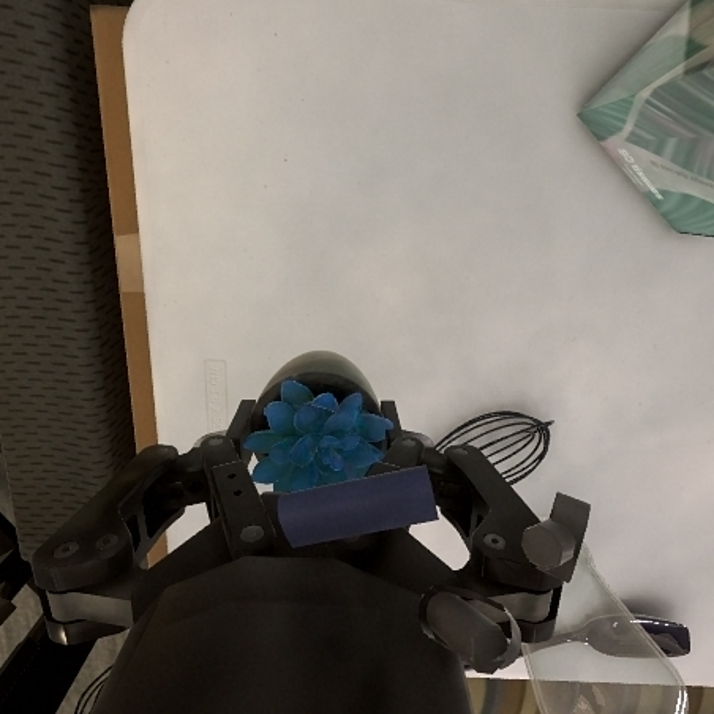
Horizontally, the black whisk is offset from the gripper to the right.
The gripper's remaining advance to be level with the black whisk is 11.1 cm.
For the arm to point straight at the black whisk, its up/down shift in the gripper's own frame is 7.0 cm down.
